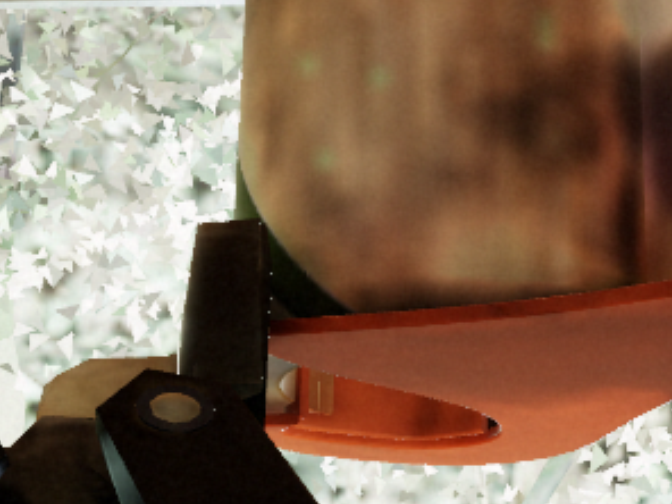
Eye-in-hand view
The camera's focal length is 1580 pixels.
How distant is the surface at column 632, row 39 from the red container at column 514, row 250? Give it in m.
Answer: 0.033
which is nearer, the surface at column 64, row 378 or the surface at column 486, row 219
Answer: surface at column 64, row 378
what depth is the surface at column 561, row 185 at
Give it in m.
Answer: 0.163
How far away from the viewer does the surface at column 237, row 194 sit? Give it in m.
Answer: 0.181
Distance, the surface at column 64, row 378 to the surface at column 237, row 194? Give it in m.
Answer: 0.051
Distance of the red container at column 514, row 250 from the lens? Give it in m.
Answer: 0.159
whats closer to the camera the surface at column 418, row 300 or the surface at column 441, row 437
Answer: surface at column 418, row 300
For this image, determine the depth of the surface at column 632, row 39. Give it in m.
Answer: 0.177
